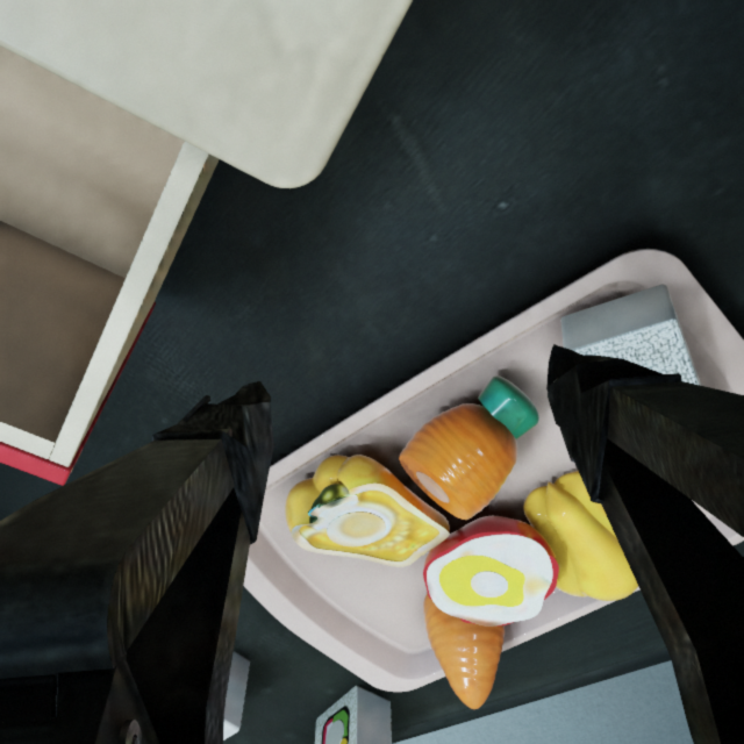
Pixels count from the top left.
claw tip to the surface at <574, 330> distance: 0.12 m.
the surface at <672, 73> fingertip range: 0.15 m.
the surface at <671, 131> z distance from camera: 0.24 m.
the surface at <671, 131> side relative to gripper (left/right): Right.
